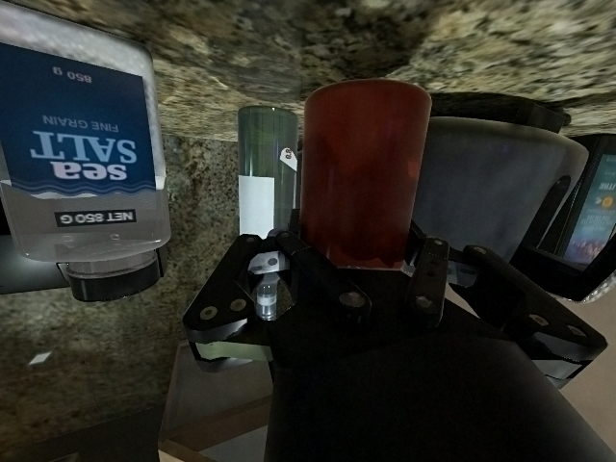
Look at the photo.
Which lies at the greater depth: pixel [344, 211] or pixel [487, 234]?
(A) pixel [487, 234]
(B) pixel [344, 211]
(A) pixel [487, 234]
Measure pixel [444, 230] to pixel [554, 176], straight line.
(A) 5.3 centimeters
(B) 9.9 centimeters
(B) 9.9 centimeters
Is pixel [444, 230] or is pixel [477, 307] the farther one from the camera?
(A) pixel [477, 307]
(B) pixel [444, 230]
(B) pixel [444, 230]
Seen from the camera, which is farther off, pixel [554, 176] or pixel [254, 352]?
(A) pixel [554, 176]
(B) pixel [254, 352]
(A) pixel [554, 176]
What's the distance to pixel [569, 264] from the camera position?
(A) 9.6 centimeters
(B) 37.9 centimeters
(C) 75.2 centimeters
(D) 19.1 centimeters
(D) 19.1 centimeters
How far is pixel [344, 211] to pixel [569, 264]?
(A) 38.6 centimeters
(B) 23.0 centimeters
(B) 23.0 centimeters
